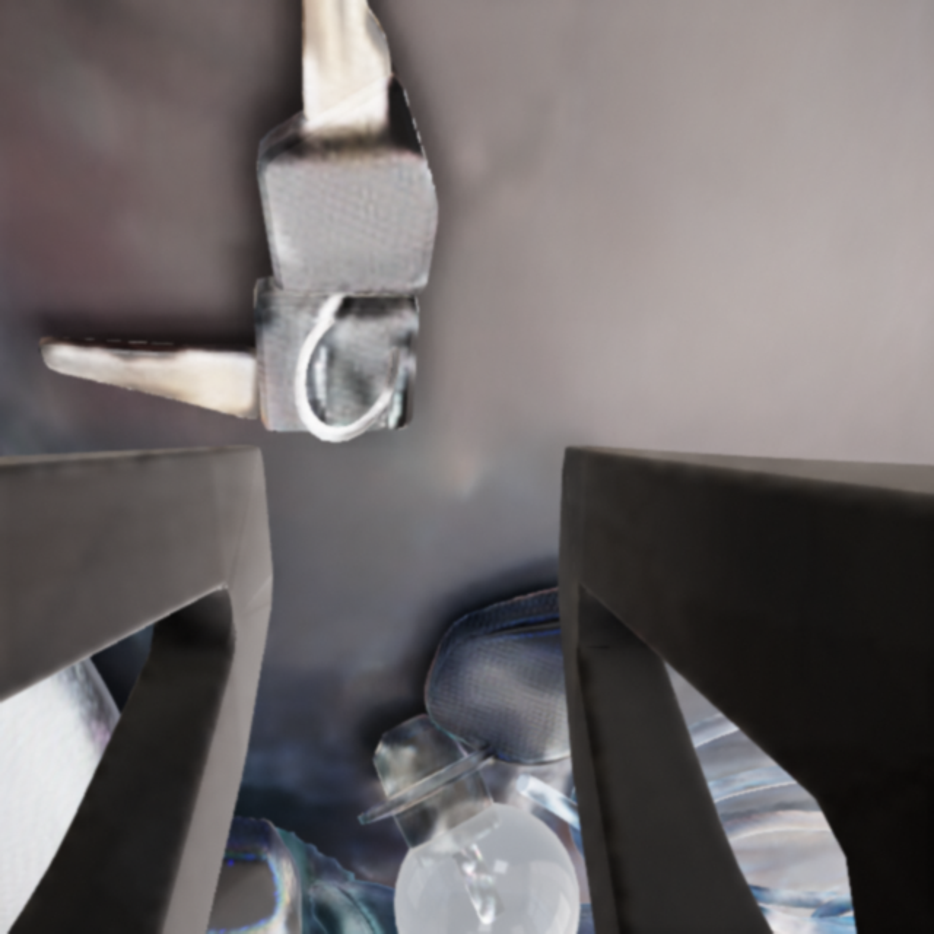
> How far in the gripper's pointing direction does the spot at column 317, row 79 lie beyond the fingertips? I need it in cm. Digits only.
3.3
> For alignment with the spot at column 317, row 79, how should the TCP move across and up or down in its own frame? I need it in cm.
left 1.1, up 3.4
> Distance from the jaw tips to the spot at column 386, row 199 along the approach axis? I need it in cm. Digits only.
3.6
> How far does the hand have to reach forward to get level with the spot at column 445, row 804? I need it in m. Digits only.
0.056
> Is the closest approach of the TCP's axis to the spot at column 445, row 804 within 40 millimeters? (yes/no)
No.
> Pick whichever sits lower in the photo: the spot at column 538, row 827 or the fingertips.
The spot at column 538, row 827.
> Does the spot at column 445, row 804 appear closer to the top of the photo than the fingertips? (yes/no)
No.
